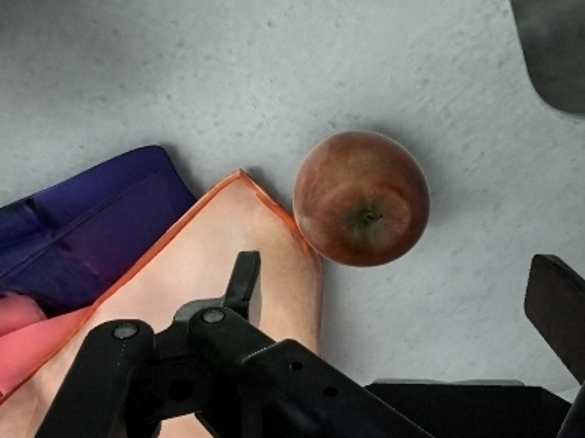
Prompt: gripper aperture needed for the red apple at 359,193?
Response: 2.4 inches

